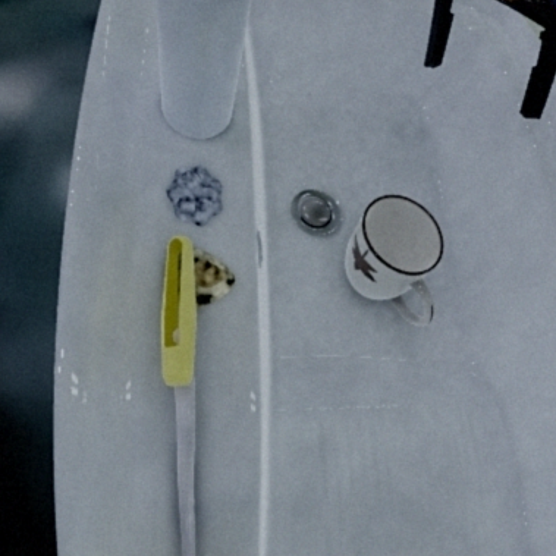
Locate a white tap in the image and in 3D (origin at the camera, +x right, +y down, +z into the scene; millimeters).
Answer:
(197, 91), at (-40, -108, 220)

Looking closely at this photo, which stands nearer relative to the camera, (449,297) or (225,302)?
(225,302)

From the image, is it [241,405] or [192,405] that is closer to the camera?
[192,405]

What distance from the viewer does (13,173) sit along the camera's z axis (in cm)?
70.1

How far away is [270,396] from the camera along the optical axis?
330mm

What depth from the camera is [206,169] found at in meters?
0.26

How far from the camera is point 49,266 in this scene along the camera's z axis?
0.67 metres

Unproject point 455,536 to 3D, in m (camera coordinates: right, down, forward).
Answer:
(0.170, 0.210, 0.293)

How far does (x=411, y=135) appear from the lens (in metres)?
0.50

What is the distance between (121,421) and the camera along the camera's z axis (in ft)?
0.64

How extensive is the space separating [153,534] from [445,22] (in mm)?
364

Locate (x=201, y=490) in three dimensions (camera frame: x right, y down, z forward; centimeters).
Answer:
(-3.9, 11.7, 20.4)

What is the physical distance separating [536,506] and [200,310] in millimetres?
364

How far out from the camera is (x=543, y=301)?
35.4 cm

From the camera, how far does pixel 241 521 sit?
207mm

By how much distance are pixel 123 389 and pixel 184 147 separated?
0.519 ft

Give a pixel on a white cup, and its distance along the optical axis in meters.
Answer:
[373, 251], 0.337 meters

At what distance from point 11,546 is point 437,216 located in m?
0.75
